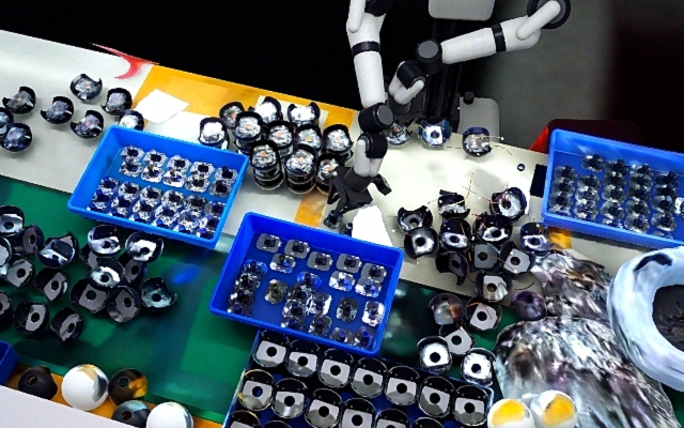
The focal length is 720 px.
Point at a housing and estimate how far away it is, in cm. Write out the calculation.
Location: (502, 281)
Endpoints: (474, 284), (511, 288)
Apparent size = sqrt((511 - 474)^2 + (288 - 284)^2) = 37 px
True size: about 8.3 cm
Depth = focal length * true size / apparent size = 720 * 8.3 / 37 = 161.5 cm
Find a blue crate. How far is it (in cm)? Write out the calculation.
Location: (99, 169)
Endpoints: (86, 166), (232, 202)
Apparent size = sqrt((232 - 86)^2 + (202 - 166)^2) = 150 px
True size: about 38.6 cm
Depth = focal length * true size / apparent size = 720 * 38.6 / 150 = 185.3 cm
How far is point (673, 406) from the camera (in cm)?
155.2
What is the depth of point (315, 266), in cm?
168.9
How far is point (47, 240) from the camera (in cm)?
172.0
